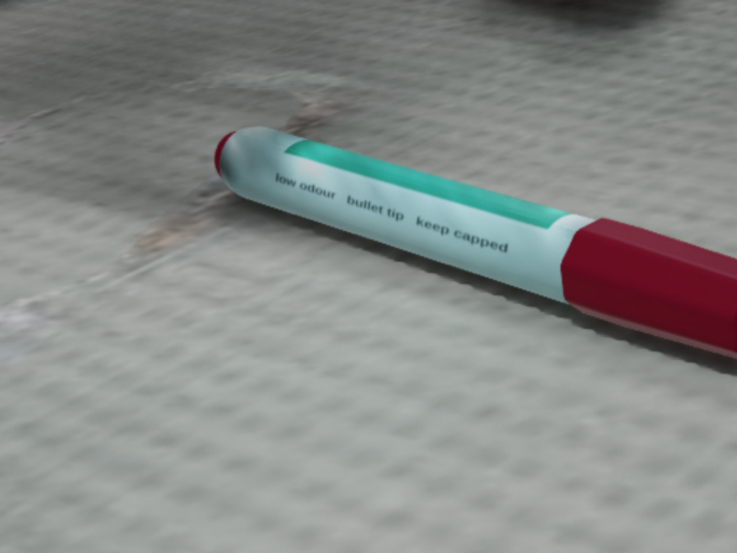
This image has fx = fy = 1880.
the marker at <463, 219> distance to camera: 33.6 cm
farther object (the point at <660, 289> | the point at <307, 202>): the point at <307, 202>
the point at <528, 226> z-depth: 32.5 cm
distance between the point at <394, 242> and the point at <307, 202>: 2.4 cm
camera range to the point at <498, 230>: 32.9 cm
depth reading for the point at <545, 224>: 32.3 cm
distance camera to the point at <500, 226>: 32.9 cm
